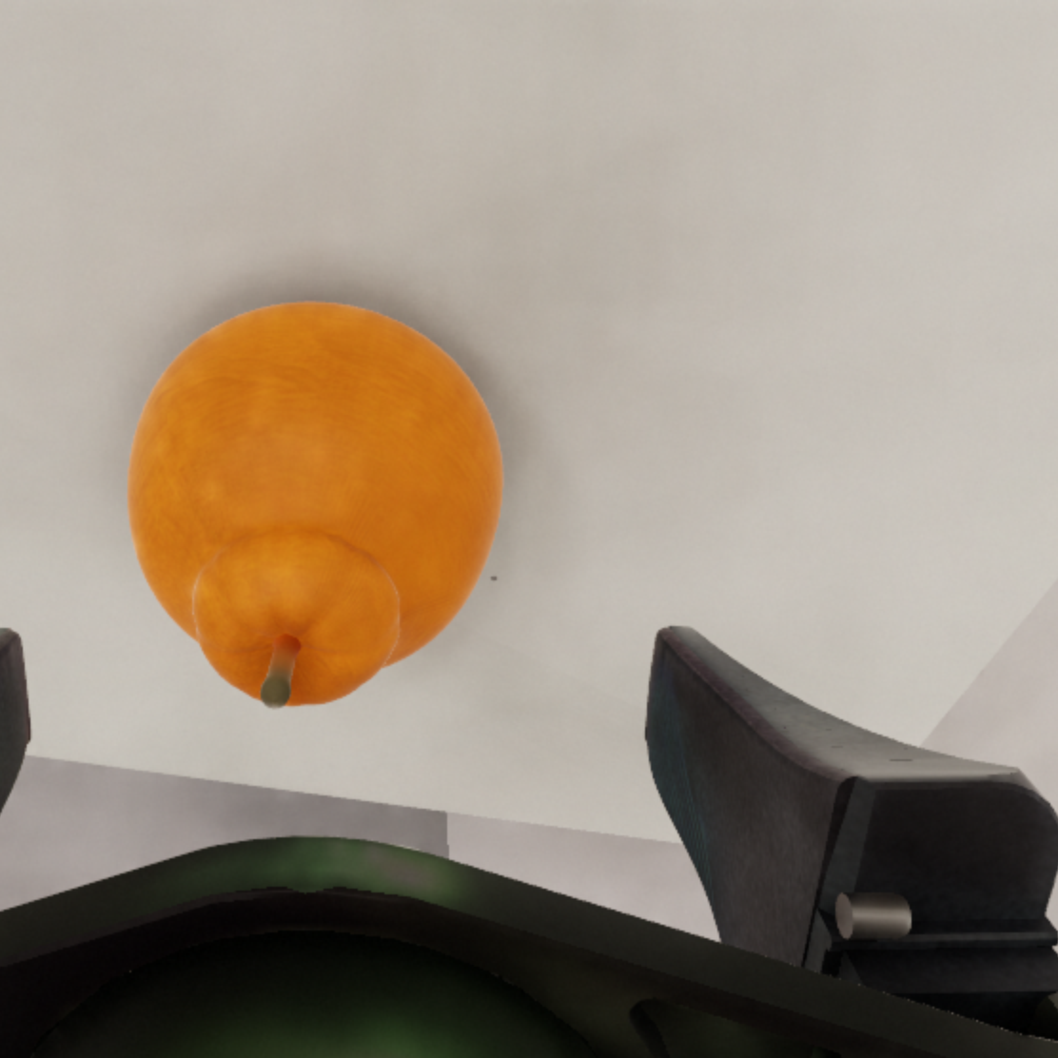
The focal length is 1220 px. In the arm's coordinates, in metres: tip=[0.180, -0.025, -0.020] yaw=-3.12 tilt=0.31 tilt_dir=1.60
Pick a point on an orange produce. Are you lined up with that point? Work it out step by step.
Orange produce: pixel (303, 514)
Spot straight below the gripper: (338, 500)
Offset right in the picture ≈ -0.006 m
Offset up in the picture ≈ -0.002 m
Picture right, in the arm's axes = (cos(yaw), sin(yaw)) = (cos(-3.12), sin(-3.12)) = (-1.000, -0.022)
Picture up, in the arm's axes = (-sin(yaw), cos(yaw)) = (0.022, -1.000)
Move = offset right * picture right + offset up * picture up = -0.006 * (-1.000, -0.022) + (-0.002) * (0.022, -1.000) = (0.006, 0.002) m
Target = tip + move = (0.180, -0.025) + (0.006, 0.002) = (0.186, -0.023) m
Distance to move = sqrt(0.006^2 + 0.002^2) = 0.006 m
Lined up (within 0.02 m)? 0.006 < 0.02, so yes
